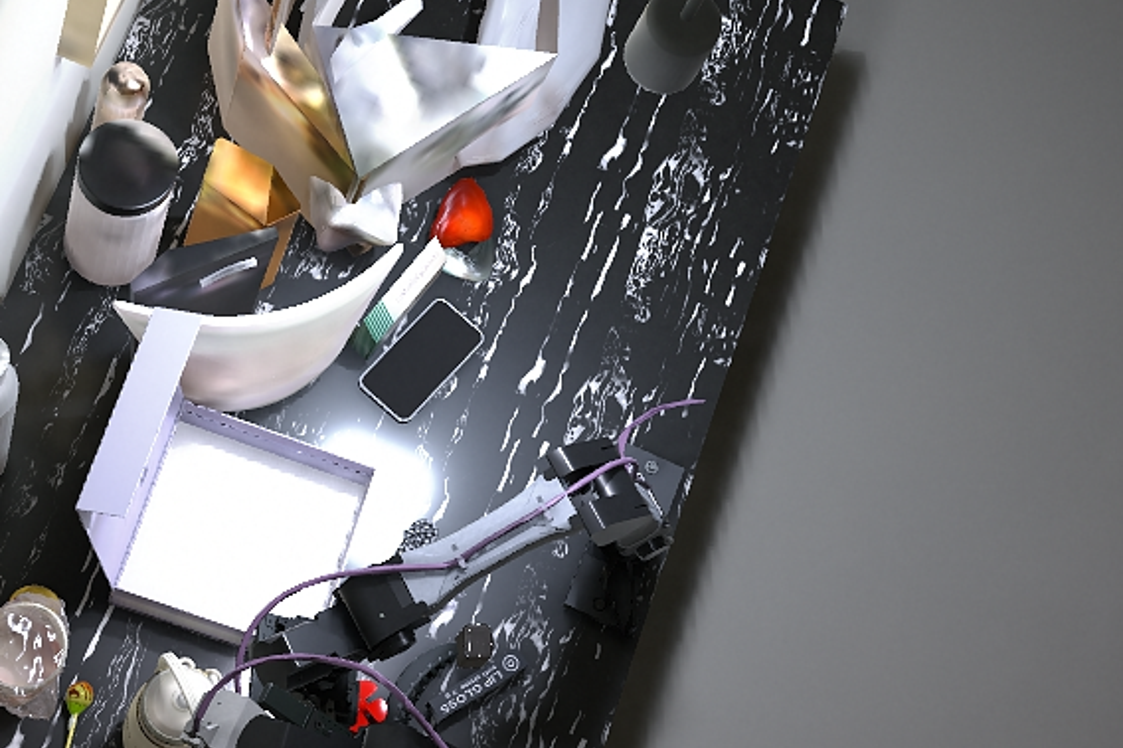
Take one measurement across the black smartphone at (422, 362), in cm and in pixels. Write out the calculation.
Physical span ≈ 7.5 cm
Opposite edges: (397, 338), (444, 383)
Span in pixels = √((444 − 397)² + (383 − 338)²) = 65 px
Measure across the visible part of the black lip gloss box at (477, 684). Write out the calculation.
Physical span ≈ 12.0 cm
Opposite edges: (430, 714), (522, 657)
Span in pixels = √((522 − 430)² + (714 − 657)²) = 108 px
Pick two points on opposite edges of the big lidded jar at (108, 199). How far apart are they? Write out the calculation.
Physical span ≈ 10.2 cm
Opposite edges: (71, 192), (165, 211)
Span in pixels = √((165 − 71)² + (211 − 192)²) = 96 px
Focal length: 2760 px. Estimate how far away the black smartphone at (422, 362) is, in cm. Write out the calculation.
Distance = focal length × physical span ÷ span in pixels = 2760 × 7.5 ÷ 65 = 318.5 cm
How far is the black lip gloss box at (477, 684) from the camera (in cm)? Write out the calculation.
Distance = focal length × physical span ÷ span in pixels = 2760 × 12.0 ÷ 108 = 306.7 cm
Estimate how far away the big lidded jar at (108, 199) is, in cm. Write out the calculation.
Distance = focal length × physical span ÷ span in pixels = 2760 × 10.2 ÷ 96 = 293.2 cm
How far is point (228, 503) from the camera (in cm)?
302.8
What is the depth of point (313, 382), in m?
3.109
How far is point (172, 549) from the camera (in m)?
2.993
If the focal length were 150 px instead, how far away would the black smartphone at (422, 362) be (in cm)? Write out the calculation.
Distance = focal length × physical span ÷ span in pixels = 150 × 7.5 ÷ 65 = 17.3 cm
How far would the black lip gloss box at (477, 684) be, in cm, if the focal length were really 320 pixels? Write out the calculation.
Distance = focal length × physical span ÷ span in pixels = 320 × 12.0 ÷ 108 = 35.6 cm
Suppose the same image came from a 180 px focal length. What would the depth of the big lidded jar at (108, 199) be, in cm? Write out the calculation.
Distance = focal length × physical span ÷ span in pixels = 180 × 10.2 ÷ 96 = 19.1 cm
